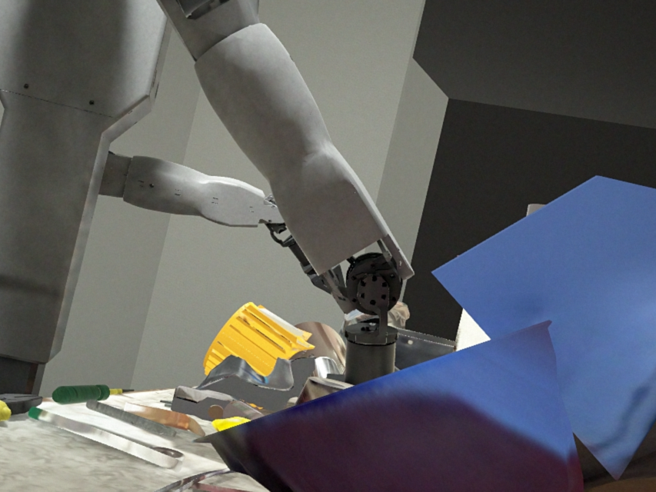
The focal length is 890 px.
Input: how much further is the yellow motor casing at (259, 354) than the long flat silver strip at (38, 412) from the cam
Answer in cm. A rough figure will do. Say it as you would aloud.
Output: Thirty-six centimetres.
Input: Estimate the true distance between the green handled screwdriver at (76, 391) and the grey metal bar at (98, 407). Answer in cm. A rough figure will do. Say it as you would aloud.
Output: Four centimetres.
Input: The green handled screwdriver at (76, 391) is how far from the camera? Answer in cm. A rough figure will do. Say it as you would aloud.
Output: One hundred fifteen centimetres.
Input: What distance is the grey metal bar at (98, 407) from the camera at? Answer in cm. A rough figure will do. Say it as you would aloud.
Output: One hundred fourteen centimetres.
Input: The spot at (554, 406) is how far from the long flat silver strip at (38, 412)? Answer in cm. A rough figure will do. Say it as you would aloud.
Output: Seventy-three centimetres.
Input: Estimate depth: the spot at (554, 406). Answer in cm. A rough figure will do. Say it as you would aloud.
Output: Forty-five centimetres.
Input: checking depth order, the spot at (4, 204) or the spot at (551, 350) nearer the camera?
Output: The spot at (551, 350).
